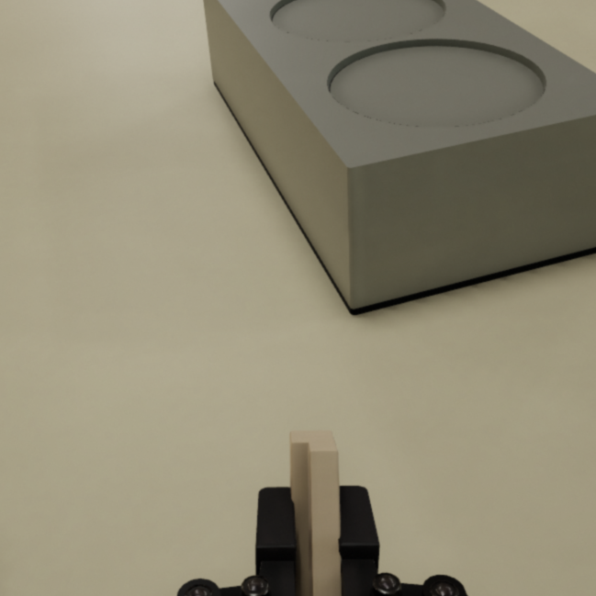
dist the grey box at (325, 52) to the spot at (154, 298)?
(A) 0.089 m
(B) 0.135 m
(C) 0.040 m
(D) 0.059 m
B
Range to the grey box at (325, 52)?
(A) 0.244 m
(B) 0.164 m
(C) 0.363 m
C
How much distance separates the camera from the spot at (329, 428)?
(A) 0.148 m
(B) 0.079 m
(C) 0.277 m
C
